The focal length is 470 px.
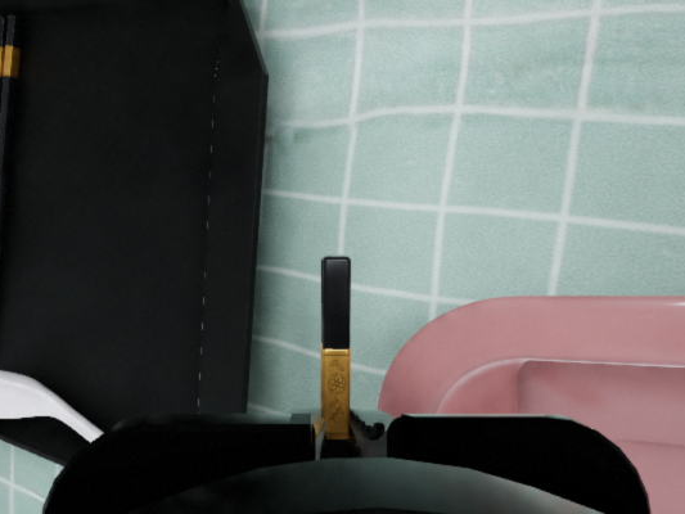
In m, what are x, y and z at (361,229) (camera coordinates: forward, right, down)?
(0.217, 0.009, -0.013)

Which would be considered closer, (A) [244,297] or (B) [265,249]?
(A) [244,297]

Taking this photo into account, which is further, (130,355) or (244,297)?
(130,355)

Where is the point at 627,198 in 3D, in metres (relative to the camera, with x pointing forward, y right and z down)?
(0.179, 0.107, -0.022)

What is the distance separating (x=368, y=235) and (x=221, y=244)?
6.8cm

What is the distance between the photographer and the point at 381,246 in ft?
0.705

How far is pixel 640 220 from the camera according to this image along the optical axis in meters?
0.179

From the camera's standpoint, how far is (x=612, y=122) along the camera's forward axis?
0.179 meters

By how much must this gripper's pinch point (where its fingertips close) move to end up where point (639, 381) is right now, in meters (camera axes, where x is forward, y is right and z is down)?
(0.069, 0.114, -0.001)

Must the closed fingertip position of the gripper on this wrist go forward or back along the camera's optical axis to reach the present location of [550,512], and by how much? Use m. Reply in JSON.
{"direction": "back", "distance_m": 0.086}

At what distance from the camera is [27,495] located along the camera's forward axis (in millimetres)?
324

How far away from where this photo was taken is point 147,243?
26.2cm

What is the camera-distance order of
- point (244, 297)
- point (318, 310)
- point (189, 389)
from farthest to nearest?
1. point (189, 389)
2. point (318, 310)
3. point (244, 297)

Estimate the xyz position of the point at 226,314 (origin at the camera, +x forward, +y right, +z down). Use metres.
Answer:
(0.214, -0.054, 0.026)

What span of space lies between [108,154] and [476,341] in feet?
0.783

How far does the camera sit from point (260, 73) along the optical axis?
19.6 centimetres

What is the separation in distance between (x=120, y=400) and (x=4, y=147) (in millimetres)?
178

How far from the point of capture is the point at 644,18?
0.173 meters

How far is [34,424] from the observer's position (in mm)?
308

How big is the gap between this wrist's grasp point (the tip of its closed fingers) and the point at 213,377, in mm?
124

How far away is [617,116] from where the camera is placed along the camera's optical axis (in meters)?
0.178

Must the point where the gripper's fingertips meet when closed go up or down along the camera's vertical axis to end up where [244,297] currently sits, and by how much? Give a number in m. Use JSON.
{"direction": "up", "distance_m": 0.030}

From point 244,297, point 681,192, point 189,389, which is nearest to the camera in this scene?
point 681,192

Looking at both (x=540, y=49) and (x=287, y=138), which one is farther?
(x=287, y=138)

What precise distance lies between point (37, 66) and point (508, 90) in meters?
0.276

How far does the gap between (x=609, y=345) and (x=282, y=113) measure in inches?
6.83
